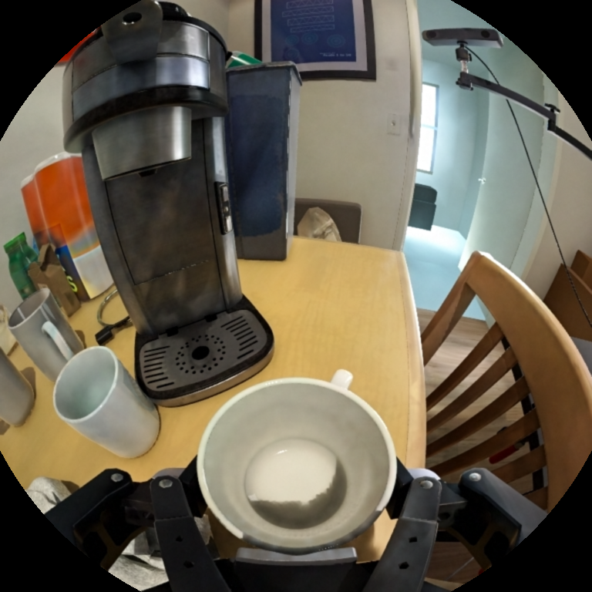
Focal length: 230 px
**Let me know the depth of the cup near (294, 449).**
0.145 meters or so.

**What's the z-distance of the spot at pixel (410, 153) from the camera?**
Close to 0.886 meters.

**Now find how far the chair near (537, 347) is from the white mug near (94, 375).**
approx 0.460 meters

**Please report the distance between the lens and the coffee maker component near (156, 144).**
About 0.095 meters from the camera.

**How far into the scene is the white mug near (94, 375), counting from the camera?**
Approximately 0.154 meters.

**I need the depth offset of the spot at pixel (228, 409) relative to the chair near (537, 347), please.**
Looks like -0.056 meters.

